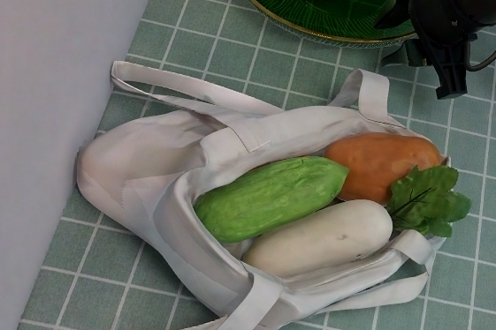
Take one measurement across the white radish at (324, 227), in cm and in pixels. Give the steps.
True size ≈ 17.5 cm
Endpoints: (249, 246), (461, 193)
Size in the image = √((461 - 249)² + (246 - 193)²) = 219 px
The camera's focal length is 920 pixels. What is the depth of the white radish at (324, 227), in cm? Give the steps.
Depth = focal length × true size / size in the image = 920 × 17.5 / 219 = 73.5 cm
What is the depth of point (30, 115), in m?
0.62
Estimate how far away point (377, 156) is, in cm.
72.4
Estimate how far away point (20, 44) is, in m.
0.57
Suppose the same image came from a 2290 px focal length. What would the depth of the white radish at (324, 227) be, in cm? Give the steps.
Depth = focal length × true size / size in the image = 2290 × 17.5 / 219 = 183.0 cm
